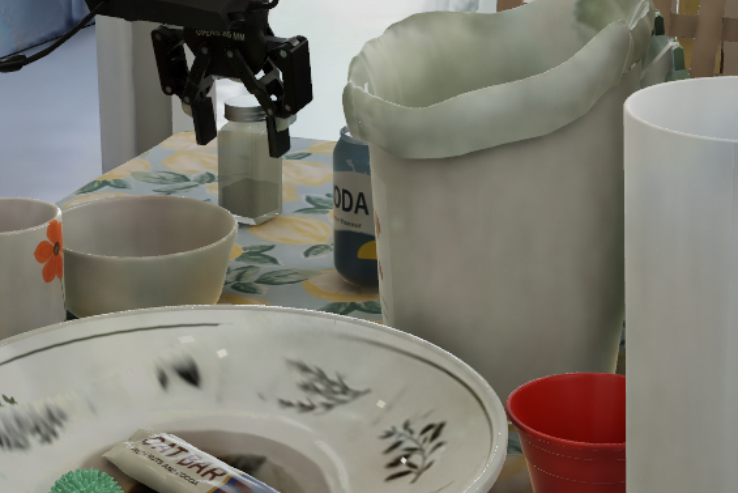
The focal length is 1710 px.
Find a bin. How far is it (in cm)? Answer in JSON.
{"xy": [493, 72], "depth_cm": 119.8}
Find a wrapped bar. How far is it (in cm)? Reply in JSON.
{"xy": [133, 457], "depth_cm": 95.5}
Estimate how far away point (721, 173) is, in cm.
64.5
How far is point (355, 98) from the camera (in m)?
1.009
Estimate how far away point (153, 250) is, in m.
1.309
